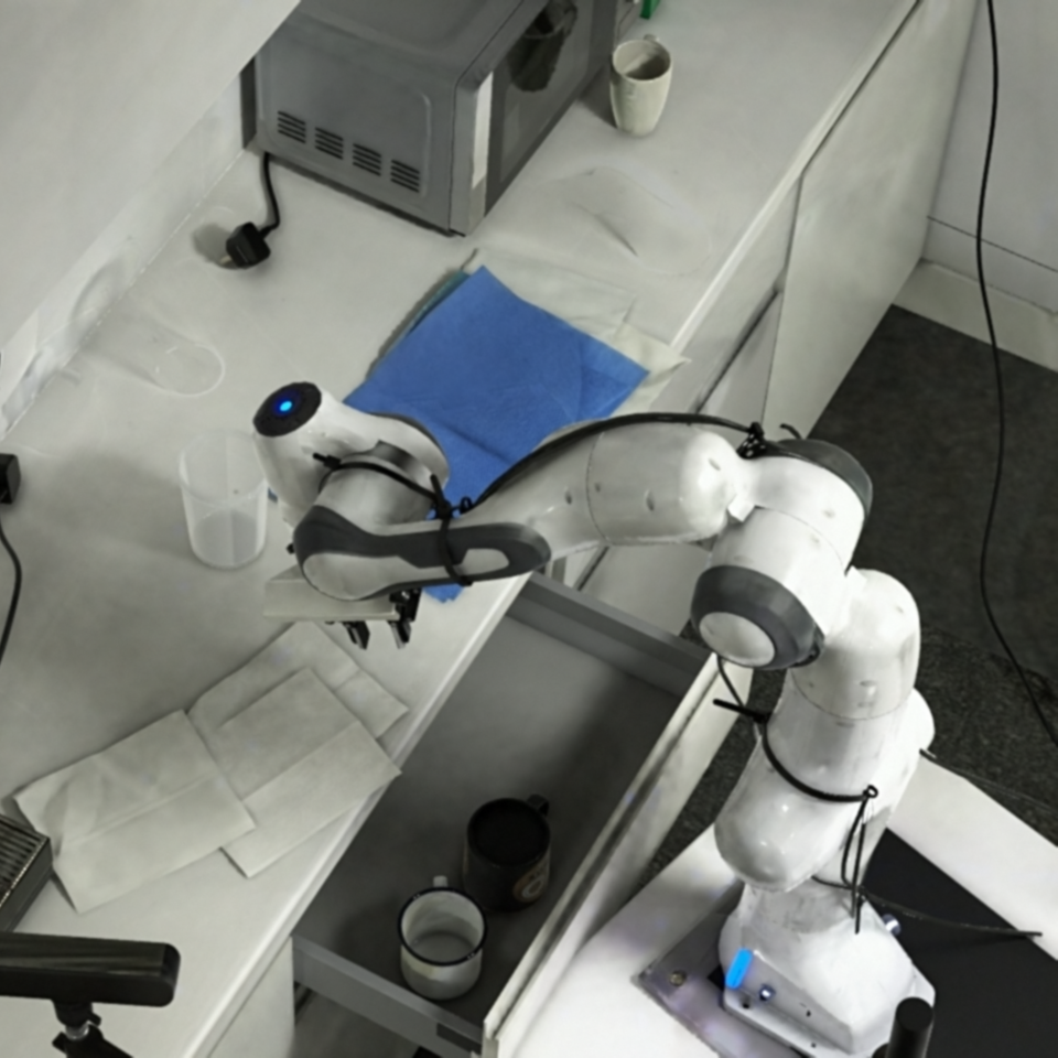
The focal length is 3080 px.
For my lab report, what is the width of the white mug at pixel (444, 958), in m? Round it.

About 0.1 metres.

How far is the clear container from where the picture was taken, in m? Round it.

About 3.3 metres.

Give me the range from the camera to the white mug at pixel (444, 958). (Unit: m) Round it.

About 3.2 metres.

